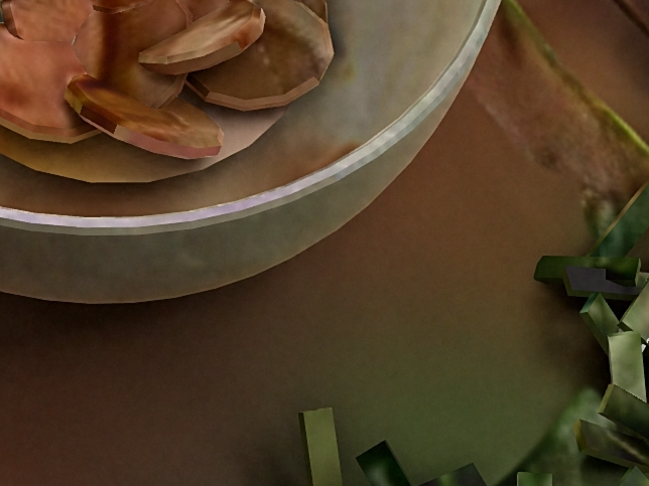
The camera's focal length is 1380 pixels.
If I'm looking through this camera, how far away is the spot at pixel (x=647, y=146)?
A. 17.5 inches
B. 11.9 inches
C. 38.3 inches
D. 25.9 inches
B

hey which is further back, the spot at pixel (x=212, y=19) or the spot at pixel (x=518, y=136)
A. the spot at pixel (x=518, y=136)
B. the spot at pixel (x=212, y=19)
A

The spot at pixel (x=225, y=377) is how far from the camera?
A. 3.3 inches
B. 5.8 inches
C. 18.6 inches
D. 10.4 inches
D

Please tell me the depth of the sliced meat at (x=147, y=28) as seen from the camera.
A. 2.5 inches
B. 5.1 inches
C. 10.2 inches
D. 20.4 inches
C

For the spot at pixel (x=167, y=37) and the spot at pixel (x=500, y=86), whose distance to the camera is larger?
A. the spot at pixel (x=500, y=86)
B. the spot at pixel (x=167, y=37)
A

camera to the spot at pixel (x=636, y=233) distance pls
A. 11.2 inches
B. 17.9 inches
A

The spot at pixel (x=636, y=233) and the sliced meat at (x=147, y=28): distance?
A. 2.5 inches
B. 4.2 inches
B

